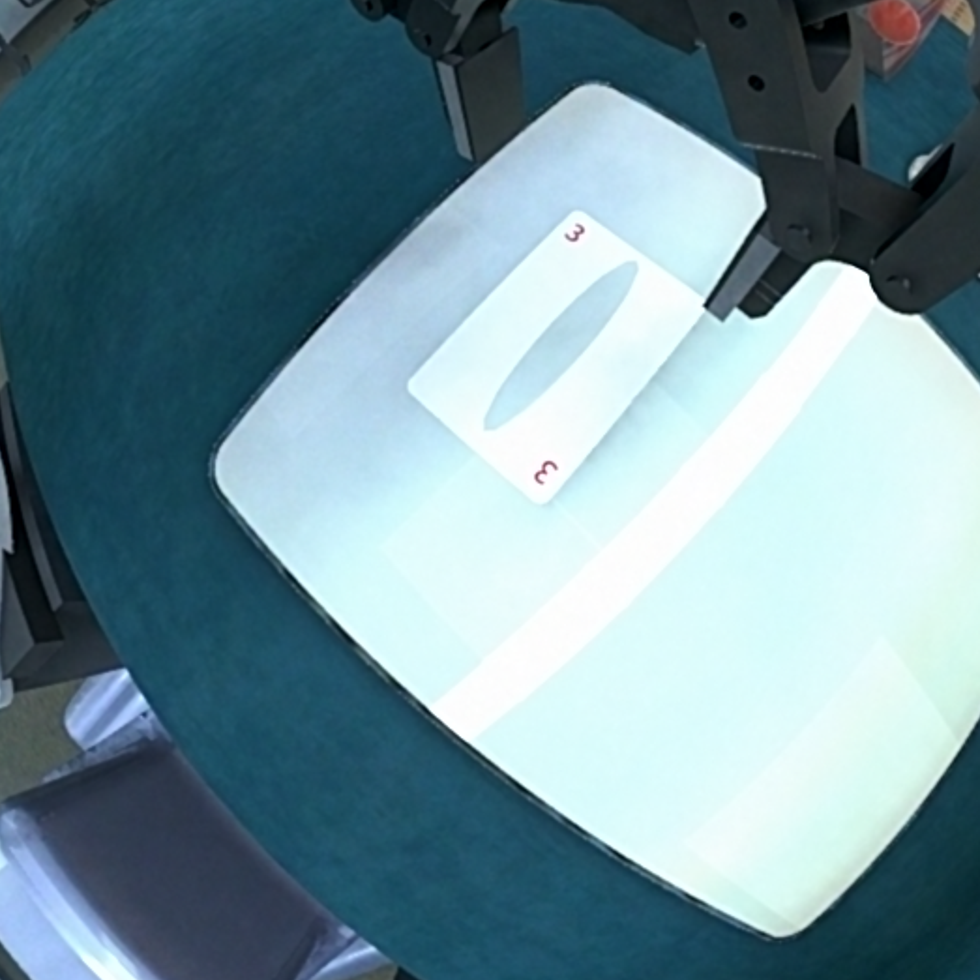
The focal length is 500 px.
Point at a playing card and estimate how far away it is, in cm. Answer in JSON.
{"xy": [534, 450], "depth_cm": 15.0}
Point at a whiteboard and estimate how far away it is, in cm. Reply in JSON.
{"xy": [814, 525], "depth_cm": 13.7}
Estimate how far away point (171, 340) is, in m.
0.18
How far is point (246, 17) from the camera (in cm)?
23.2
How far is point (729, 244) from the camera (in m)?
0.16
